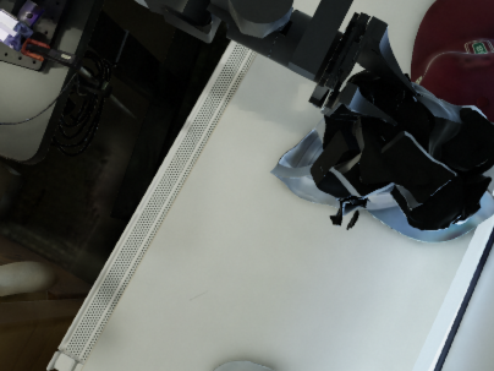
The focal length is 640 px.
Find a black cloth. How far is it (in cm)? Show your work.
Position in the image: (459, 154)
Opposite edges: (322, 137), (491, 180)
Size in pixels = sqrt((491 - 322)^2 + (180 - 137)^2) = 174 px
Actual size: about 19.5 cm
Distance from the camera = focal length * actual size / size in pixels = 640 * 19.5 / 174 = 71.7 cm
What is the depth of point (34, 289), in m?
1.273
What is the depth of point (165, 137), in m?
1.632
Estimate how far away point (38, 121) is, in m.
0.986
